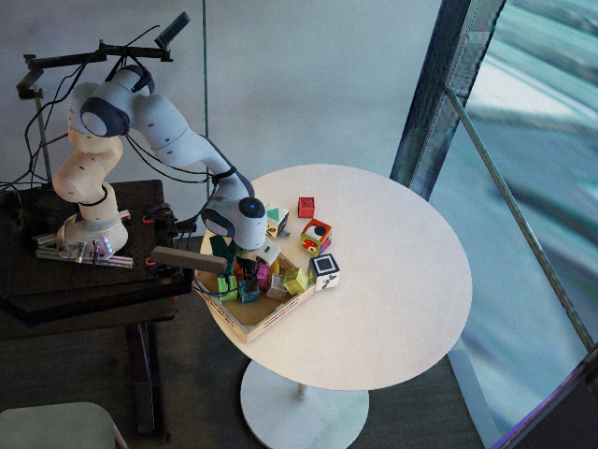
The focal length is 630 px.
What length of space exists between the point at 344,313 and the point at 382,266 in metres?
0.24

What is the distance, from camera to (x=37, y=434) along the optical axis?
7.434ft

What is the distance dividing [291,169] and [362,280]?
1.760 ft

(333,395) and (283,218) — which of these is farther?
(333,395)

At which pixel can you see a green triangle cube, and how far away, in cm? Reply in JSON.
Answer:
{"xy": [276, 211], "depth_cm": 210.4}

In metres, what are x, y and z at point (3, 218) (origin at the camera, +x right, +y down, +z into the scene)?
(-1.002, -0.021, 2.125)

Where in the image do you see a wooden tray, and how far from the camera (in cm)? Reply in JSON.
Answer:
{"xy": [236, 317], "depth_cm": 192.2}

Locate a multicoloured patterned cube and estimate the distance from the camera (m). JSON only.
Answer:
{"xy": [312, 232], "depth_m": 2.062}

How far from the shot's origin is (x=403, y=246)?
7.123 ft

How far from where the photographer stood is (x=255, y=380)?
9.557 feet

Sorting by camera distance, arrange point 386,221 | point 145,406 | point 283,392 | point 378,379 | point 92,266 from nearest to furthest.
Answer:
point 378,379
point 92,266
point 386,221
point 145,406
point 283,392

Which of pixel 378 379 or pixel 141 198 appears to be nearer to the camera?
pixel 378 379

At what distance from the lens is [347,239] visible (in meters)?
2.17

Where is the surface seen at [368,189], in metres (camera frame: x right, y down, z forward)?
(0.258, -0.130, 2.326)

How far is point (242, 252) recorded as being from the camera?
1.72m

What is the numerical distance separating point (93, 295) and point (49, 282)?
0.481 ft

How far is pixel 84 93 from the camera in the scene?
156.6cm

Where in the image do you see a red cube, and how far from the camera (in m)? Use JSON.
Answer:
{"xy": [309, 204], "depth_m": 2.182}

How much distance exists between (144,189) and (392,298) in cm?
97.0

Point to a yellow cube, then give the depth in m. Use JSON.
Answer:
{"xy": [293, 285], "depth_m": 1.934}

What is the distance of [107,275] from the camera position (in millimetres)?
2005

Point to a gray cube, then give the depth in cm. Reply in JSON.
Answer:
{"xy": [273, 290], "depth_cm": 194.6}

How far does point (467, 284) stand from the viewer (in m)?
2.10
